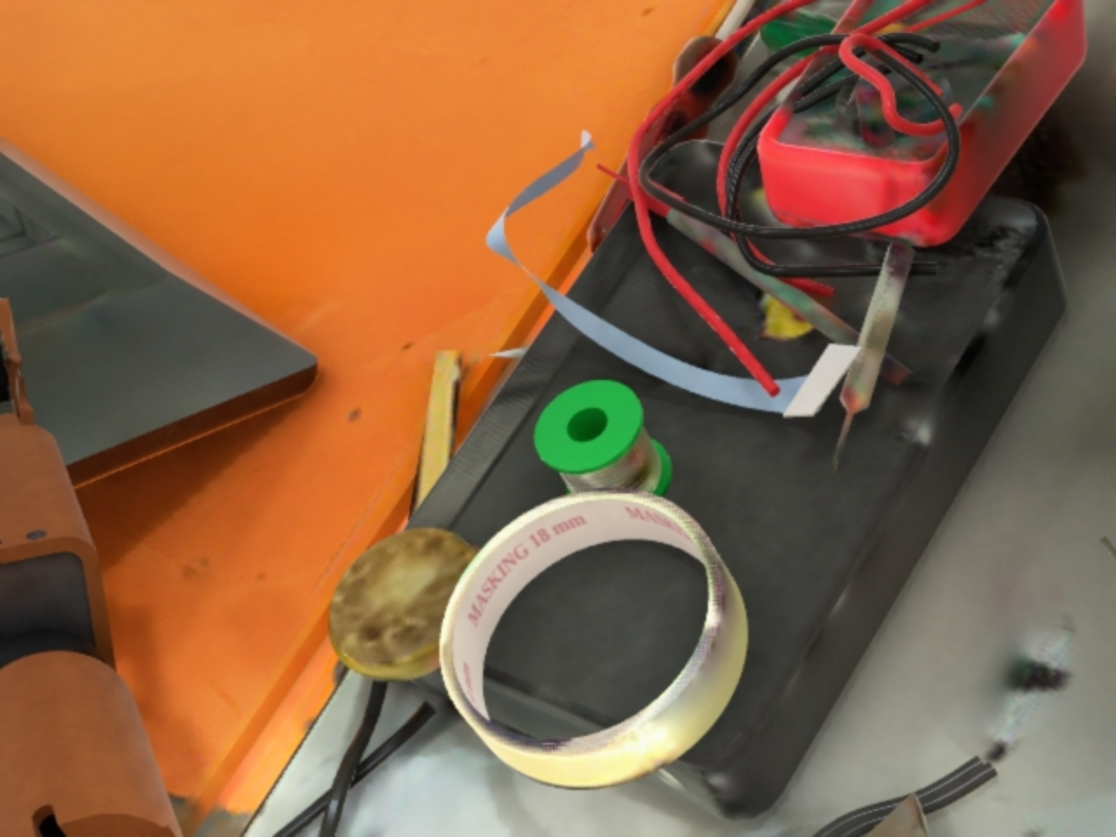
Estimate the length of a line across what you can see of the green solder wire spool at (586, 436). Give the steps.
Physical size ≈ 3.5 cm
Edges: (533, 436), (650, 438)
Size in the image = √((650 − 533)² + (438 − 436)²) = 117 px
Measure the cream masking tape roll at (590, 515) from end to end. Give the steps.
Physical size ≈ 8.5 cm
Edges: (479, 735), (711, 542)
Size in the image = √((711 − 479)² + (735 − 542)²) = 302 px
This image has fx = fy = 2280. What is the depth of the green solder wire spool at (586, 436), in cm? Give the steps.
Distance from the camera = focal length × physical size ÷ size in the image = 2280 × 3.5 ÷ 117 = 68.2 cm
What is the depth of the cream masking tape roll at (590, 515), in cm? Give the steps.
Distance from the camera = focal length × physical size ÷ size in the image = 2280 × 8.5 ÷ 302 = 64.2 cm
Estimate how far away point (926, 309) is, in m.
0.702
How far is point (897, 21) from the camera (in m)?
0.772
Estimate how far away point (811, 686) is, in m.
0.653
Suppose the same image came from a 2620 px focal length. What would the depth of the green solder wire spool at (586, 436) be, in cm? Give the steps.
Distance from the camera = focal length × physical size ÷ size in the image = 2620 × 3.5 ÷ 117 = 78.4 cm
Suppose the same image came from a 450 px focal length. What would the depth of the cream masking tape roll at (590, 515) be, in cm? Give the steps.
Distance from the camera = focal length × physical size ÷ size in the image = 450 × 8.5 ÷ 302 = 12.7 cm
